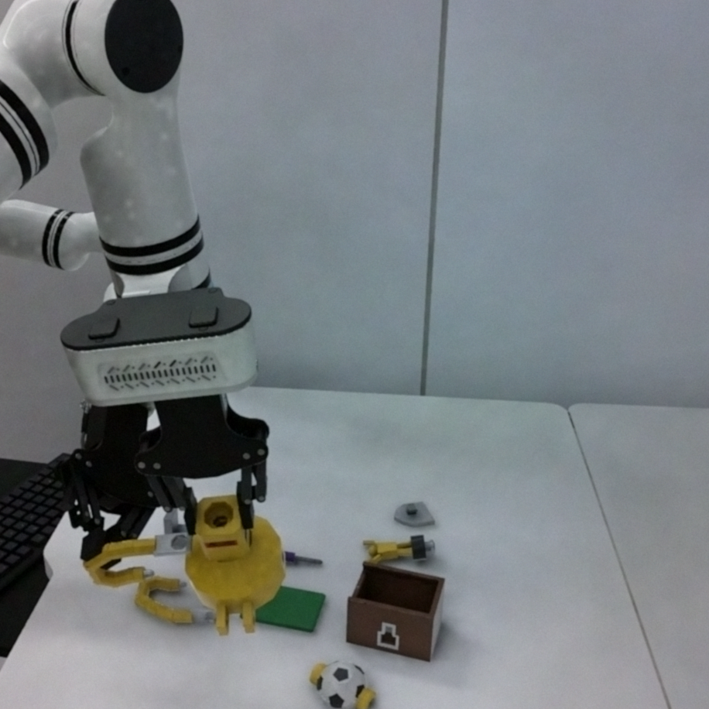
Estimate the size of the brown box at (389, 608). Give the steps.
Physical span ≈ 9.2 cm
Endpoints: (347, 598), (441, 621)
Span in the image = √((441 − 347)² + (621 − 598)²) = 97 px
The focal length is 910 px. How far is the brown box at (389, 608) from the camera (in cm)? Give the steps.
Distance = focal length × physical span / span in the image = 910 × 9.2 / 97 = 86.3 cm
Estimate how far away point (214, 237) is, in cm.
125.2
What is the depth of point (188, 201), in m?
0.504
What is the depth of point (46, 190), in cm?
151.1
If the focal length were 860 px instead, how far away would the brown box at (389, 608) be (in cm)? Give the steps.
Distance = focal length × physical span / span in the image = 860 × 9.2 / 97 = 81.6 cm
